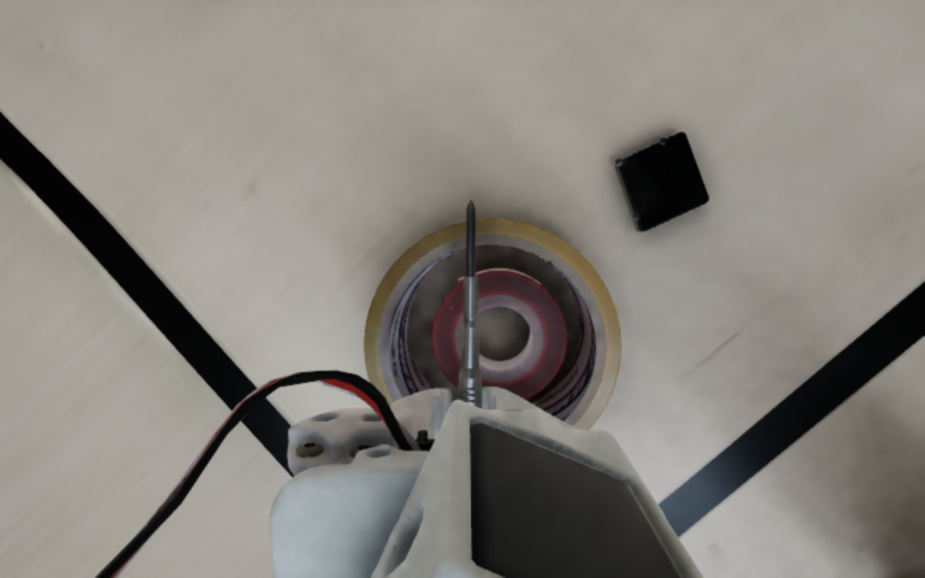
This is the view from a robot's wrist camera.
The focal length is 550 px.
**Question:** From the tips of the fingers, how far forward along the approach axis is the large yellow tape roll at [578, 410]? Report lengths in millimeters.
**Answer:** 14 mm

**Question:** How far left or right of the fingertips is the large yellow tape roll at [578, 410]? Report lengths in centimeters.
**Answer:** right by 5 cm

